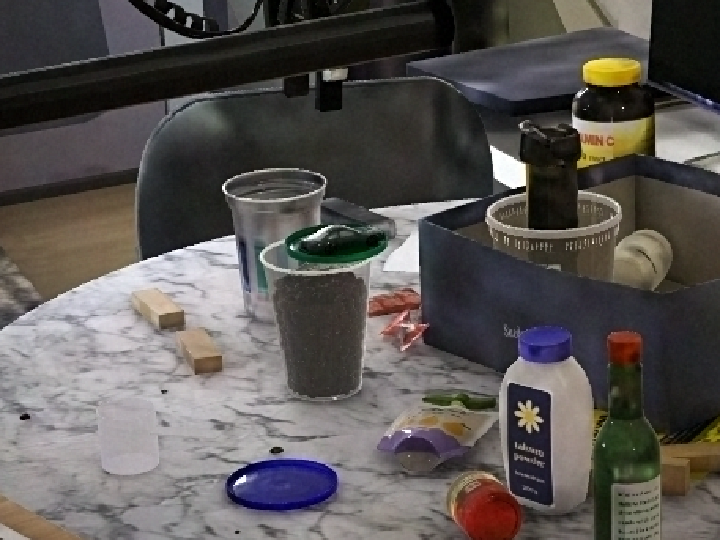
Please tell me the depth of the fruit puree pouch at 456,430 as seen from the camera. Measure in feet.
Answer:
6.9 ft or so.
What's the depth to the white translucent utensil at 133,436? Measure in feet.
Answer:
Approximately 6.9 ft.
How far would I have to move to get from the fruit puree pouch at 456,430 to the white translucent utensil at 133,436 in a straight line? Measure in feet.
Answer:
Straight line: 0.8 ft.
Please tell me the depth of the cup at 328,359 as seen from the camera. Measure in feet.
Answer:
About 7.3 ft from the camera.
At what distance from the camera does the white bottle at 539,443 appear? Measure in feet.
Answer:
Roughly 6.5 ft.
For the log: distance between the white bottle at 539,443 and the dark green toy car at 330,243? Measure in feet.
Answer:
Around 1.0 ft.
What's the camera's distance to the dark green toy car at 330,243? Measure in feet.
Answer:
Approximately 7.3 ft.
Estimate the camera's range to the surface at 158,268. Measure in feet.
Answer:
That's 8.5 ft.
